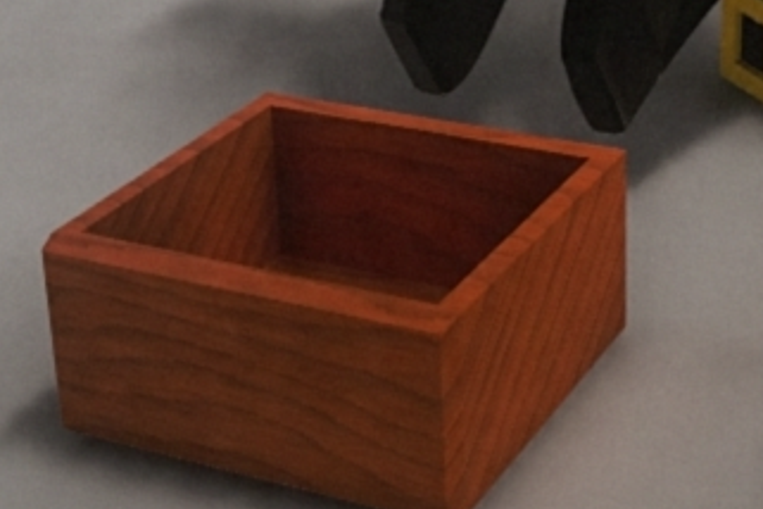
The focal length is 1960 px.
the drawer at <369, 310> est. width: 2.8 inches
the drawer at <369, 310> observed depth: 8.3 inches
